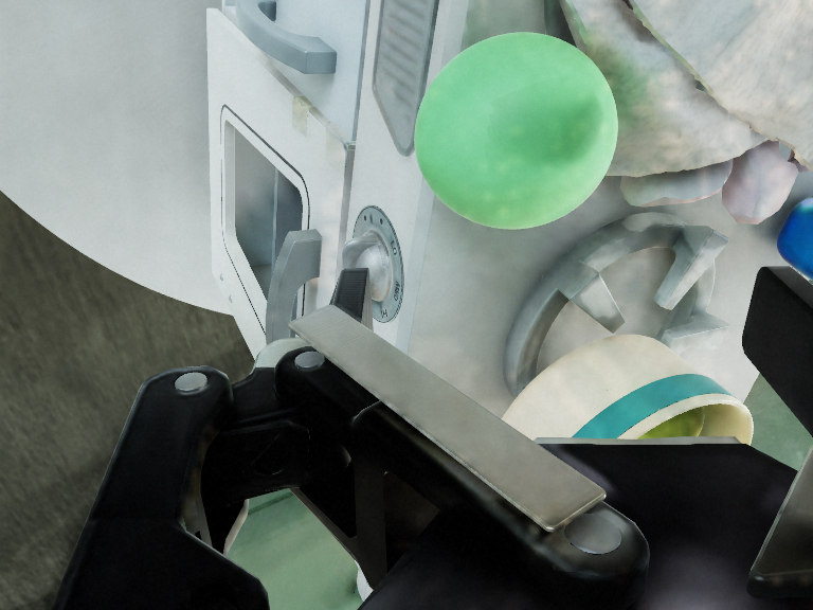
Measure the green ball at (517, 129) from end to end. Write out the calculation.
True size ≈ 6.4 cm
Endpoints: (444, 203), (589, 58)
Size in pixels = sqrt((589 - 444)^2 + (203 - 58)^2) = 205 px
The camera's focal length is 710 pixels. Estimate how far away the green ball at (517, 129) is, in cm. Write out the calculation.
Distance = focal length * true size / size in pixels = 710 * 6.4 / 205 = 22.2 cm
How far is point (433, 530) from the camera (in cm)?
8.9
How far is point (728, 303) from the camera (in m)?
0.438
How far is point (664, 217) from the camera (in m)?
0.353
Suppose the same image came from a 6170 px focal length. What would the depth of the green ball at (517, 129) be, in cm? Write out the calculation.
Distance = focal length * true size / size in pixels = 6170 * 6.4 / 205 = 192.6 cm
